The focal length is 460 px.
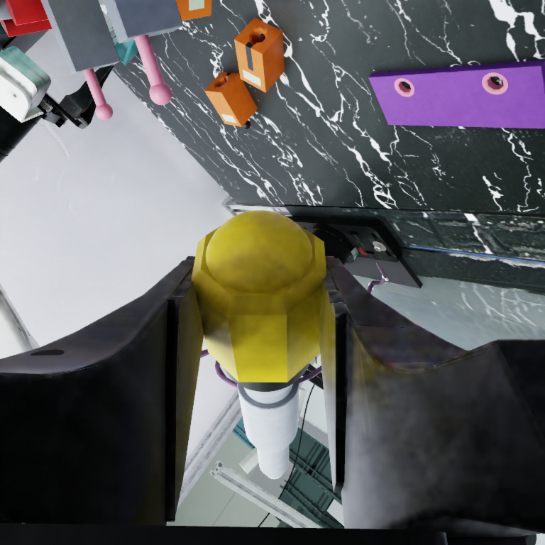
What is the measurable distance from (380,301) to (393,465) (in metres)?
0.04

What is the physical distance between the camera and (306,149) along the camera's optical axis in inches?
20.87

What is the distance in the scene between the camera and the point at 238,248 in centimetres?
11.5

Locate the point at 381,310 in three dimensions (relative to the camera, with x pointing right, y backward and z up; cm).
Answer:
(2.3, -9.8, -0.8)

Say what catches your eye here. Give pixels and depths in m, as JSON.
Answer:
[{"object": "yellow-headed rod", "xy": [250, 326], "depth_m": 0.119}, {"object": "orange rectangular block", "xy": [230, 107], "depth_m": 0.495}]

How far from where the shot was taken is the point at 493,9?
0.895 ft

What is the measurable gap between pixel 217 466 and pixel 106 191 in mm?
589

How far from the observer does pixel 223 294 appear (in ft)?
0.38

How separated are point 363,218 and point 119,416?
0.54 metres

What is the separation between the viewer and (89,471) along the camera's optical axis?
0.07 meters

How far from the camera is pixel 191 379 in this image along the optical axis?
0.412ft

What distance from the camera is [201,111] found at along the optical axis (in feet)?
2.02

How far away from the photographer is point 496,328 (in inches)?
23.77

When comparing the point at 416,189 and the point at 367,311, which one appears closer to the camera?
the point at 367,311

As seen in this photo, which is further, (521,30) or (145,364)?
(521,30)

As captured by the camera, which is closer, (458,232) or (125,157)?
(458,232)

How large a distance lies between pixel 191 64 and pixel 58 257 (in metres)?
0.40

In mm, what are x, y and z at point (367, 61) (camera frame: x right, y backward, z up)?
(75, -365, 166)
